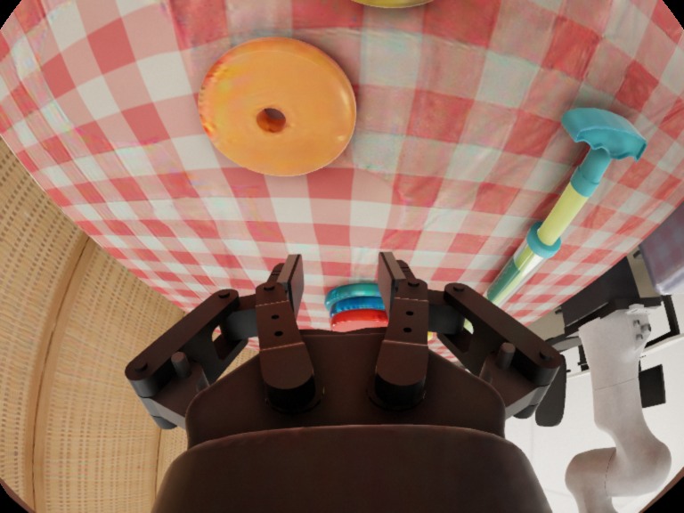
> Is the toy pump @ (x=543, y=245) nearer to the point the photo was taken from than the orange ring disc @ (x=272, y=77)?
no
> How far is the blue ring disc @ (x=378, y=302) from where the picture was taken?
313 mm
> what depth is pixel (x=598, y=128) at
95 mm
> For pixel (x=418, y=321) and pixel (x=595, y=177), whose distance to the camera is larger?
pixel (x=595, y=177)
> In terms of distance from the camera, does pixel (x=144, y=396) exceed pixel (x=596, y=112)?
no
